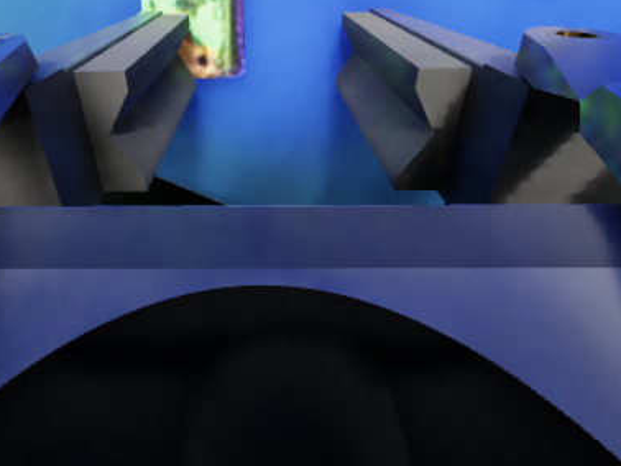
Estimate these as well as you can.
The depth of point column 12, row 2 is 0.08 m.
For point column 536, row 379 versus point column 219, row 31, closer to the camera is point column 536, row 379.
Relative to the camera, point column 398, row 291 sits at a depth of 0.02 m.
